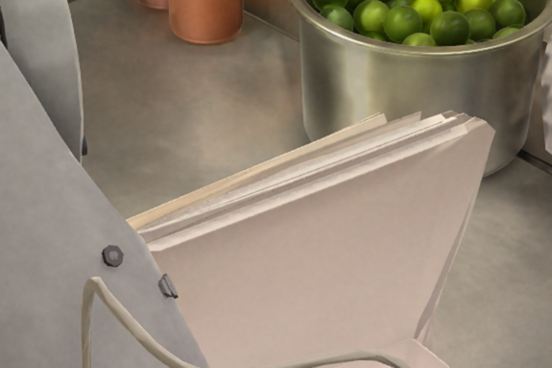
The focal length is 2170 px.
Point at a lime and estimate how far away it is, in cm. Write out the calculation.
Location: (365, 12)
Opposite edges: (371, 0), (371, 30)
Apparent size = 30 − 0 = 30 px
Actual size ≈ 2.1 cm
Depth = focal length × actual size ÷ apparent size = 2170 × 2.1 ÷ 30 = 151.9 cm
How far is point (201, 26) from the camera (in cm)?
153.9
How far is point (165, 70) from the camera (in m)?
1.520
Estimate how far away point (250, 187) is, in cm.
95.3
